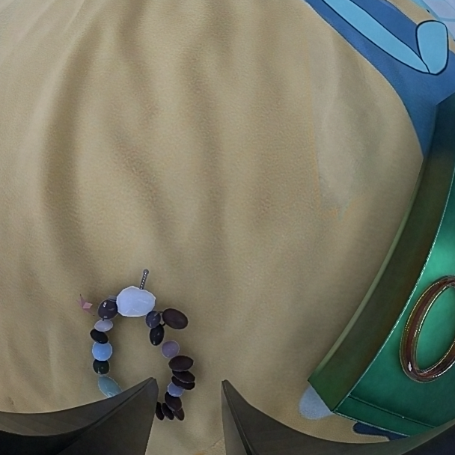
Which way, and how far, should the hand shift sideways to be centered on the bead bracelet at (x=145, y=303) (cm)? left: 1.9
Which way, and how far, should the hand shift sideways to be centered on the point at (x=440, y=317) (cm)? right: 16.5
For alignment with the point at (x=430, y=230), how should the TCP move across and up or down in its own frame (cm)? right: 11.9 and up: 6.8
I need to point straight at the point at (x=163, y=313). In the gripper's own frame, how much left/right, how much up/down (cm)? left: 1.2 and up: 2.8
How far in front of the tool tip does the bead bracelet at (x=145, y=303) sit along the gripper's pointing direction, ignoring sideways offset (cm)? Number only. 2.0
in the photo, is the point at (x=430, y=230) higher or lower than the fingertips higher
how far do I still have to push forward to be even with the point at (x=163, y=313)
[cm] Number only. 2.1
